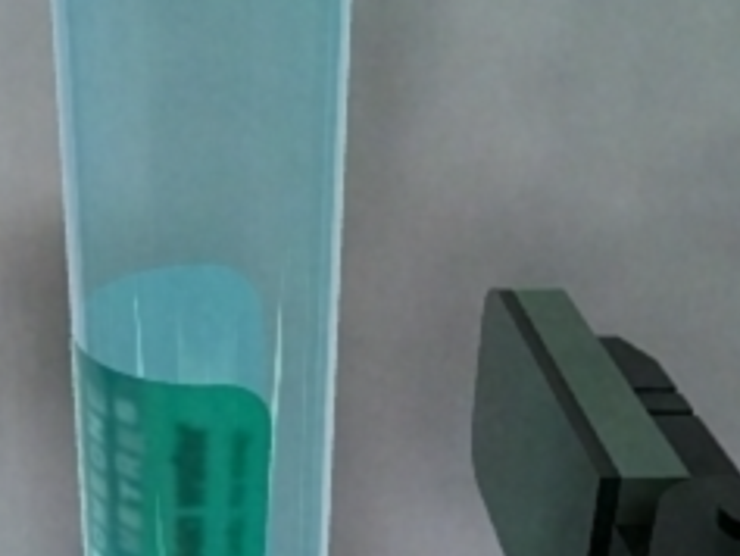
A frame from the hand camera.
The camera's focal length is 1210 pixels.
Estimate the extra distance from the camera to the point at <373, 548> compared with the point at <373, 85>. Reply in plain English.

That's about 2.6 cm.

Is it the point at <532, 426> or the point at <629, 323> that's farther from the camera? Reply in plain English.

the point at <629, 323>

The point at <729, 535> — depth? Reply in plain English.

Depth: 8.2 cm.

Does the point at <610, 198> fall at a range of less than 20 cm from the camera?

Yes.

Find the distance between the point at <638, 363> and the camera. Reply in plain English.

It's roughly 11.6 cm from the lens.

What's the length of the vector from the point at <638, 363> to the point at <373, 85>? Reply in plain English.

About 4.5 cm apart.

